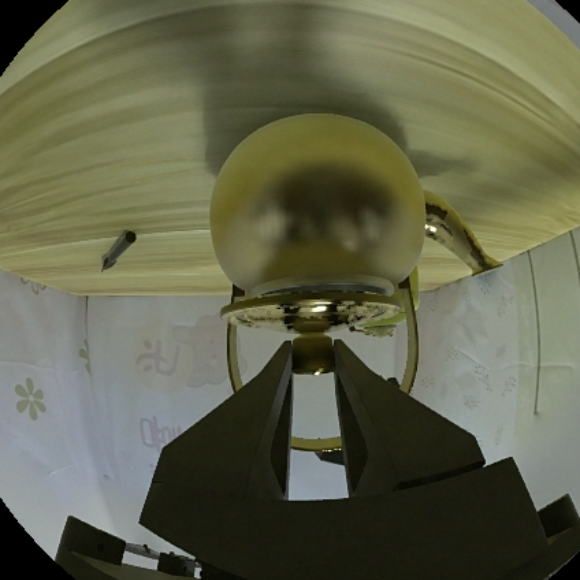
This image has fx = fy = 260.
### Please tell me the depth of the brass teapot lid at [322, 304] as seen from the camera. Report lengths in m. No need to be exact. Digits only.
0.08

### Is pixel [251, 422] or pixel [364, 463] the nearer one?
pixel [251, 422]

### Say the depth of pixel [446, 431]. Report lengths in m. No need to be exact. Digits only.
0.04

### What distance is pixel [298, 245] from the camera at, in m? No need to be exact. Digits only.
0.10

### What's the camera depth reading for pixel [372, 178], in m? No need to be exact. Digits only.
0.09

